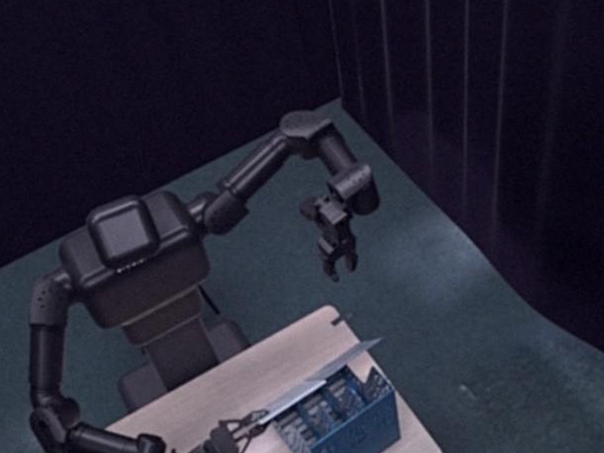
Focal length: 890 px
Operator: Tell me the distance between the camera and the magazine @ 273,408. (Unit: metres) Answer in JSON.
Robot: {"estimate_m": 2.17}
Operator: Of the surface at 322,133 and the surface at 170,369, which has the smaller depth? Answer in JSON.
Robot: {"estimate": "surface at 322,133"}
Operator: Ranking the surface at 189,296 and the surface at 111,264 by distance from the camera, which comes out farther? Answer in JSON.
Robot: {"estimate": "surface at 189,296"}
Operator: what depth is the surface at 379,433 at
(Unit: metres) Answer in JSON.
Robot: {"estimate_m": 2.25}
